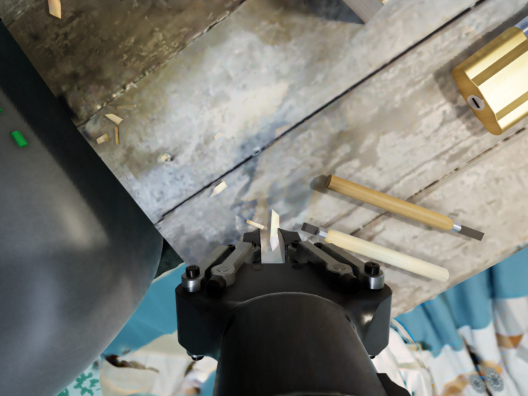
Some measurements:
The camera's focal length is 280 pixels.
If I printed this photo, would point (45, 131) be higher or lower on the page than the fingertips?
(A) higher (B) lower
(A) higher

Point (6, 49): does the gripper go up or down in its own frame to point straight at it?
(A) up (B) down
(A) up

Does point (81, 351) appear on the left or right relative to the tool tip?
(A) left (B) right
(A) left

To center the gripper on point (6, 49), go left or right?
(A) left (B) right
(A) left

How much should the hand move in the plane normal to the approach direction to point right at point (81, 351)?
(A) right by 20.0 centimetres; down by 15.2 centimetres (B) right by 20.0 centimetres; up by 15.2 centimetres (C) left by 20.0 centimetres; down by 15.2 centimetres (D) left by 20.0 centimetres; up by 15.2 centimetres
(C) left by 20.0 centimetres; down by 15.2 centimetres

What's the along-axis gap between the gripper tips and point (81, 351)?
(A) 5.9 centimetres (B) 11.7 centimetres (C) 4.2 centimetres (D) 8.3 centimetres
(C) 4.2 centimetres

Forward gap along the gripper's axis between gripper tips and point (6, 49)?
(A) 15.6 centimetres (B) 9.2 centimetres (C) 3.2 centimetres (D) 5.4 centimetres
(B) 9.2 centimetres

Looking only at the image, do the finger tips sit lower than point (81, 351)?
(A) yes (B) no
(B) no

